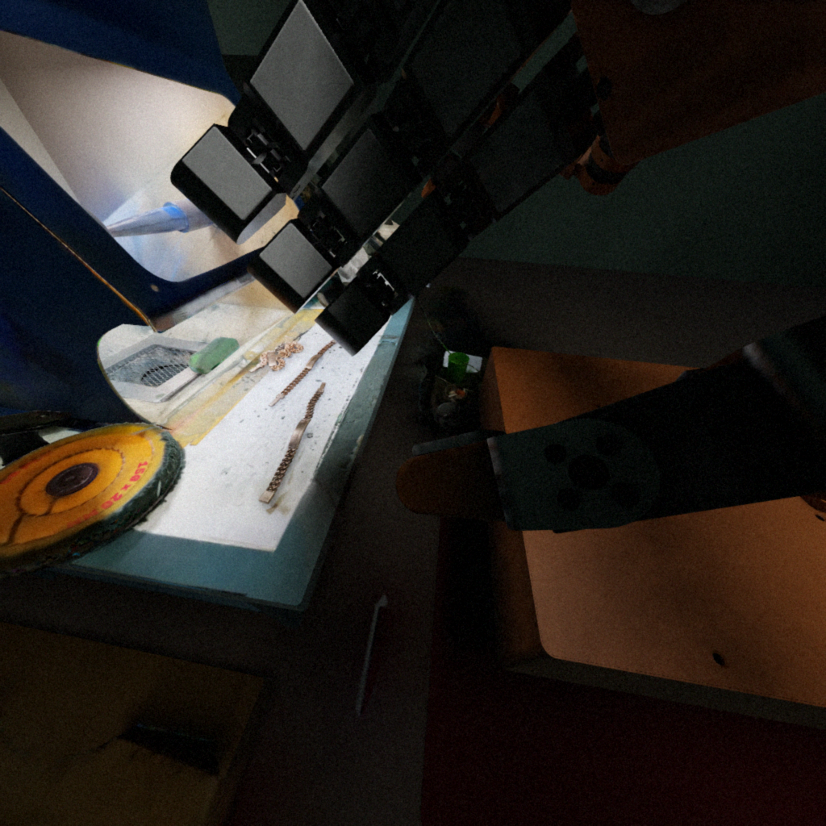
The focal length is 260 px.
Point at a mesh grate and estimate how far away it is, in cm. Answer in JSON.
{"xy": [139, 349], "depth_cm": 49.7}
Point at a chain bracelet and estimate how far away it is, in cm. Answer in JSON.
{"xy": [270, 494], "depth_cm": 25.1}
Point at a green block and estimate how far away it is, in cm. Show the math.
Location: (220, 353)
Endpoints: (191, 370), (236, 339)
Size in pixels = √((236 − 191)² + (370 − 339)²) = 55 px
Real size ≈ 9.6 cm
Distance = focal length × real size / size in pixels = 260 × 9.6 / 55 = 45.4 cm
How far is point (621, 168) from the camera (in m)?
0.380
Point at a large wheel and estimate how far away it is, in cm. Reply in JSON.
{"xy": [89, 488], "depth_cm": 23.4}
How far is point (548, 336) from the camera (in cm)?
143.7
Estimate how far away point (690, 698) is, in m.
0.293
